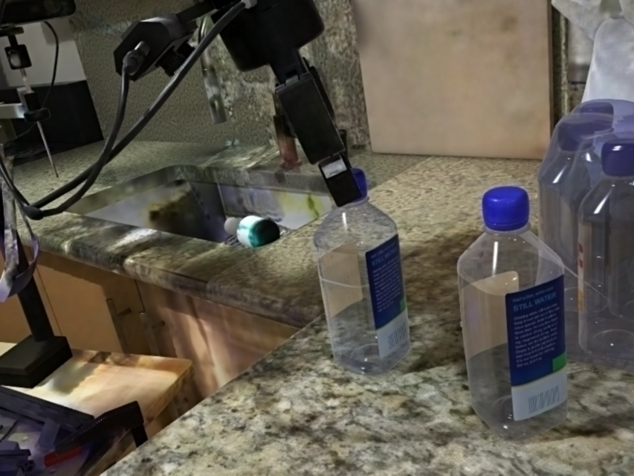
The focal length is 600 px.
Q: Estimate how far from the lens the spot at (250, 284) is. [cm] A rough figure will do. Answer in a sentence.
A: The distance from the camera to the spot at (250, 284) is 77 cm.
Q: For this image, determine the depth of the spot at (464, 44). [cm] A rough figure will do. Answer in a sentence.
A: Looking through the camera, the spot at (464, 44) is about 105 cm away.
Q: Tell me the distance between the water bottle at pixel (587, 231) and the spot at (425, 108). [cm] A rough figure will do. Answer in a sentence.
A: The direct distance between the water bottle at pixel (587, 231) and the spot at (425, 108) works out to 73 cm.
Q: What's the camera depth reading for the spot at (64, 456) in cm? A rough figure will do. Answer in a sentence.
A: From where the picture was taken, the spot at (64, 456) is about 68 cm away.
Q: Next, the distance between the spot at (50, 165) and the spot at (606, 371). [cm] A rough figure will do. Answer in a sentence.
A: The estimated distance from the spot at (606, 371) to the spot at (50, 165) is 167 cm.
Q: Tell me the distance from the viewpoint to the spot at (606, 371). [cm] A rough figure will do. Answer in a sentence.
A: The camera sees the spot at (606, 371) at a depth of 49 cm.
